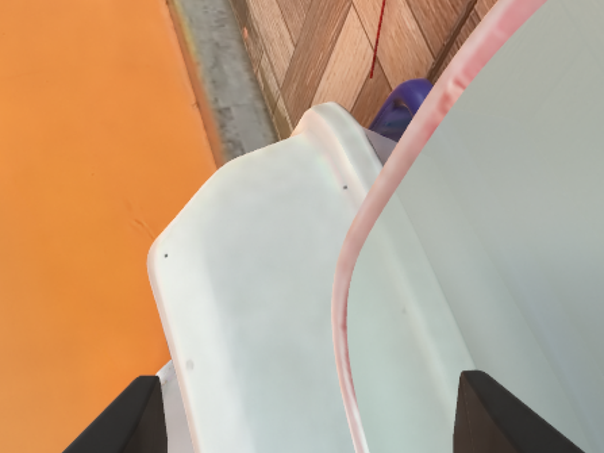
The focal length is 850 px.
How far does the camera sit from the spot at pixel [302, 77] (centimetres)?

Estimated at 67.7 cm.

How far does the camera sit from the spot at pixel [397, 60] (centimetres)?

Estimated at 53.3 cm.

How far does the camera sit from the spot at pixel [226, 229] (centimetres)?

Estimated at 34.3 cm.

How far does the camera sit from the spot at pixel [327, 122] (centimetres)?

Estimated at 36.4 cm.

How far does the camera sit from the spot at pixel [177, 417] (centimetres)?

Estimated at 55.2 cm.

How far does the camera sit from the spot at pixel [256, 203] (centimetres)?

Estimated at 34.9 cm.

